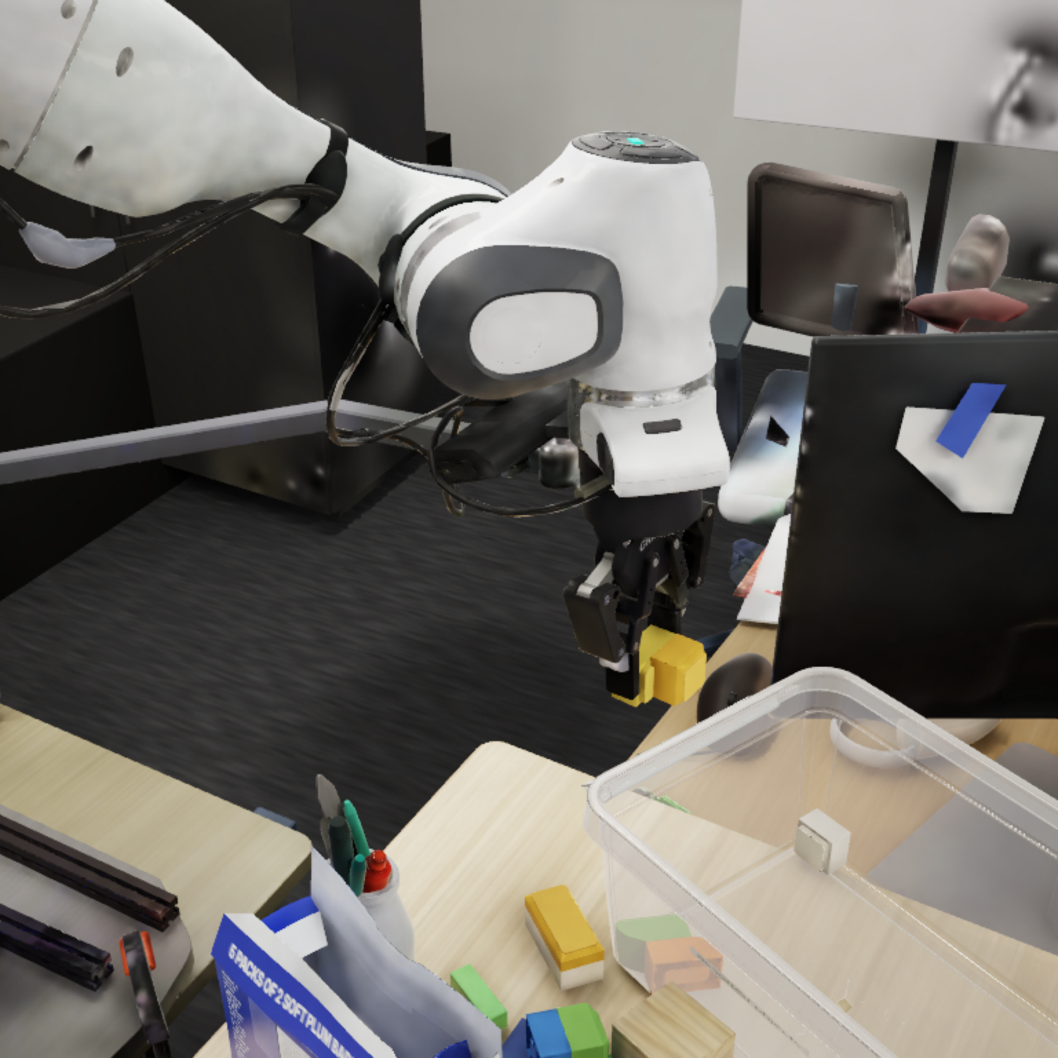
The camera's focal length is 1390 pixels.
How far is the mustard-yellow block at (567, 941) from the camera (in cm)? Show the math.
True span: about 7.0 cm
Edges: (540, 891), (589, 983)
Apparent span = sqrt((589 - 540)^2 + (983 - 891)^2) = 104 px
Depth = focal length * true span / apparent span = 1390 * 7.0 / 104 = 93.6 cm
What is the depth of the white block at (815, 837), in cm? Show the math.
True span: about 4.4 cm
Edges: (797, 825), (847, 860)
Apparent span = sqrt((847 - 797)^2 + (860 - 825)^2) = 61 px
Depth = focal length * true span / apparent span = 1390 * 4.4 / 61 = 100.3 cm
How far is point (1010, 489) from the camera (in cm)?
100.1
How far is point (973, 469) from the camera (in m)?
0.998
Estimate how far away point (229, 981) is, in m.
0.828
